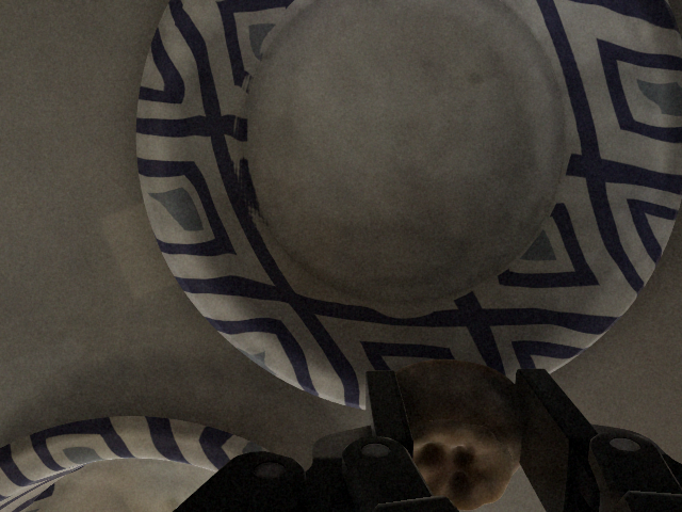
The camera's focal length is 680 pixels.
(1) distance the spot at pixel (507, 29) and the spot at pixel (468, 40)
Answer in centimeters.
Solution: 1.2 cm
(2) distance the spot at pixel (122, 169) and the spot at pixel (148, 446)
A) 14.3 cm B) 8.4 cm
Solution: B)
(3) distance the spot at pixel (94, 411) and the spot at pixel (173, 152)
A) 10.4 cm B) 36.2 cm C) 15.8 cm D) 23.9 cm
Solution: A)
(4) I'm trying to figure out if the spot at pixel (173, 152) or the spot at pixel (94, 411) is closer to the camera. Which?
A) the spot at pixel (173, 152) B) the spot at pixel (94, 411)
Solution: A)
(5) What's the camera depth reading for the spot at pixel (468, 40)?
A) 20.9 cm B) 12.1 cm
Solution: A)
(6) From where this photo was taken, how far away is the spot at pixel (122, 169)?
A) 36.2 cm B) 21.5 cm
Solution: B)
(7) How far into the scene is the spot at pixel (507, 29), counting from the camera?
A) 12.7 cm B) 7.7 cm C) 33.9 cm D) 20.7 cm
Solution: D)
